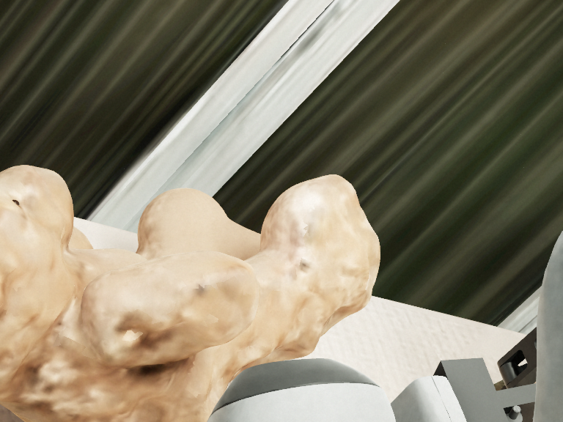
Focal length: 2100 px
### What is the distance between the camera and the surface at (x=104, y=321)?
approximately 121 cm

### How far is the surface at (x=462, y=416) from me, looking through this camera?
approximately 108 cm

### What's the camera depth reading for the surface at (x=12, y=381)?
approximately 121 cm

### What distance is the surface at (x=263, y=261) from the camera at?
approximately 132 cm

